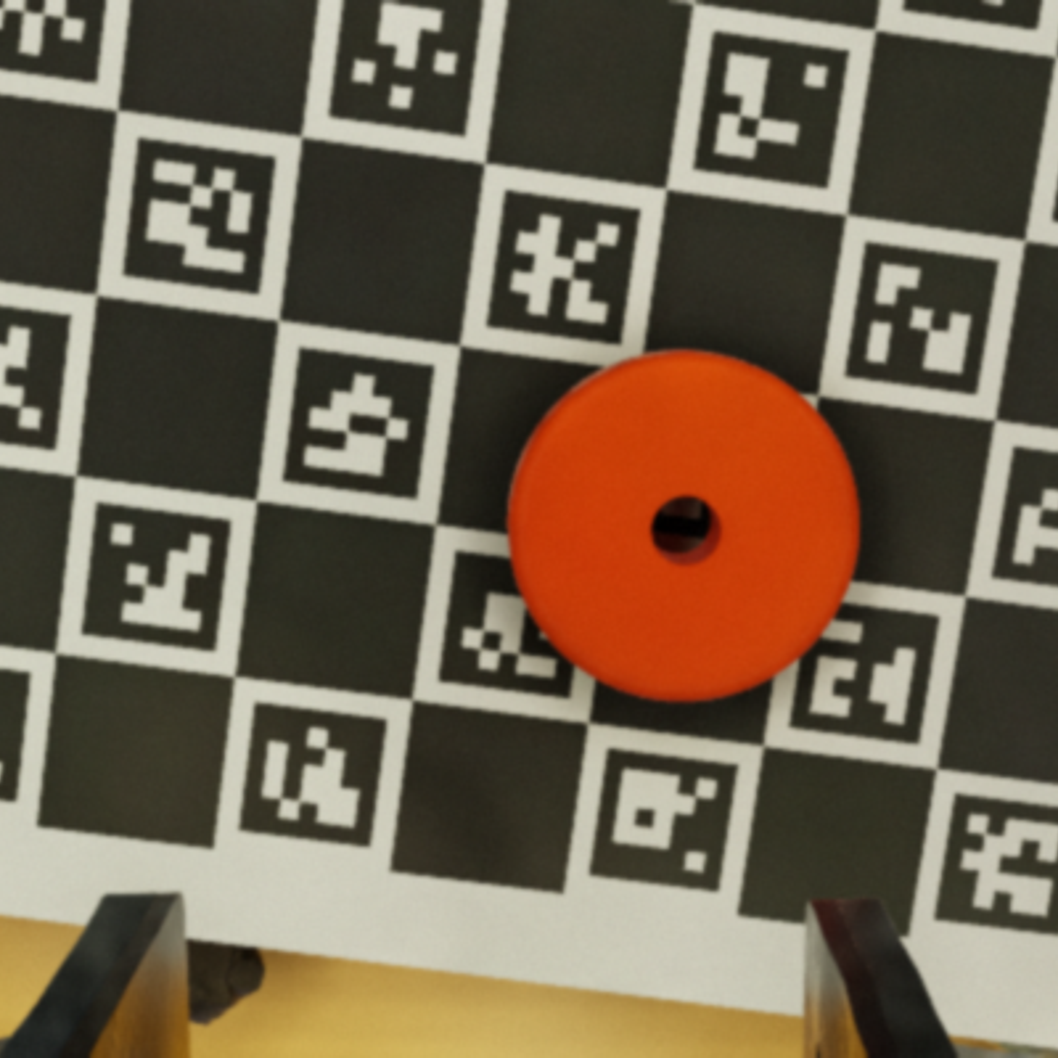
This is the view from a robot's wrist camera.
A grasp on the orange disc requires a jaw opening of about 3.8 cm.
